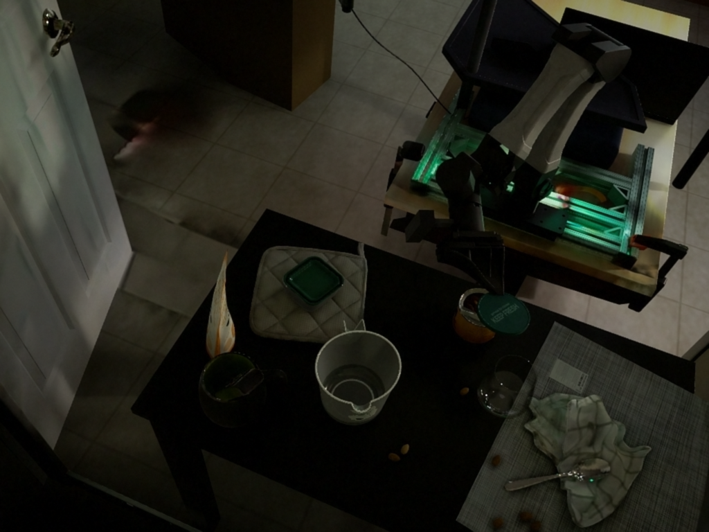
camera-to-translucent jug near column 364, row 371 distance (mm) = 1083
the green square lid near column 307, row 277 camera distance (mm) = 1146
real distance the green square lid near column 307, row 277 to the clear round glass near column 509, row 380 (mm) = 407
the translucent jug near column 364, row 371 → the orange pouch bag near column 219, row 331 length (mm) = 265
